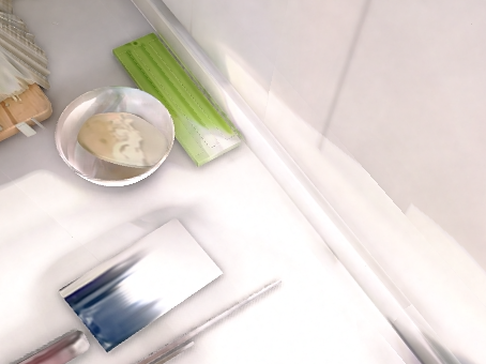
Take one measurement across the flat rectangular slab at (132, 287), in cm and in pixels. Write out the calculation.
Physical span ~ 17.4 cm
Opposite edges: (82, 322), (197, 243)
Span in pixels = sqrt((197 - 82)**2 + (322 - 243)**2) = 140 px
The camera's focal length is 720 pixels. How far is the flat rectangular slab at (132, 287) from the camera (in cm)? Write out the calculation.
Depth = focal length * physical span / span in pixels = 720 * 17.4 / 140 = 89.5 cm
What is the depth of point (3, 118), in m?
1.015
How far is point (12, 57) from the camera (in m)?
1.035
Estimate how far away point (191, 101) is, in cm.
107.4
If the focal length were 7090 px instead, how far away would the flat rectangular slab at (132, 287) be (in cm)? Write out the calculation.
Depth = focal length * physical span / span in pixels = 7090 * 17.4 / 140 = 881.2 cm
